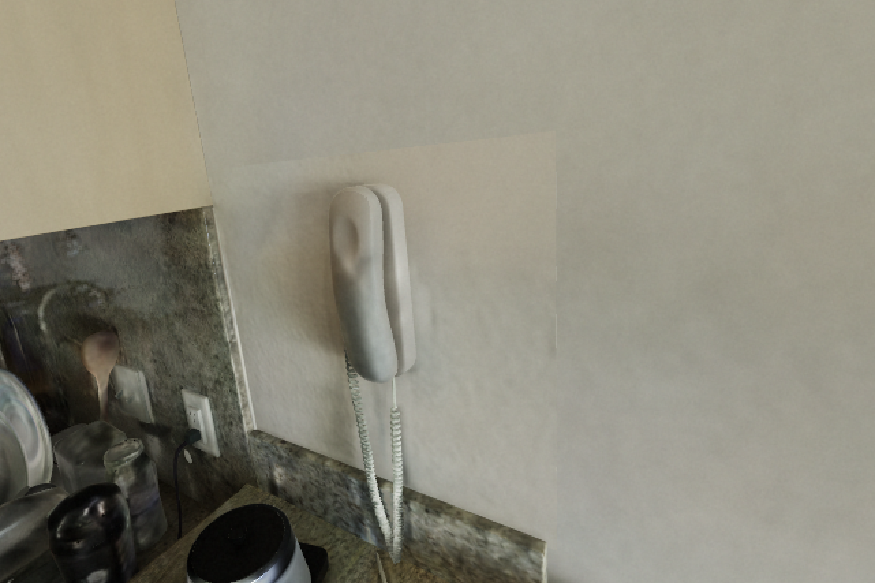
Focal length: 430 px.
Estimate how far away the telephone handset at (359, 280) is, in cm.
45.7
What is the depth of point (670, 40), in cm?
30.3
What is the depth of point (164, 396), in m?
0.826
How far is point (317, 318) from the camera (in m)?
0.568
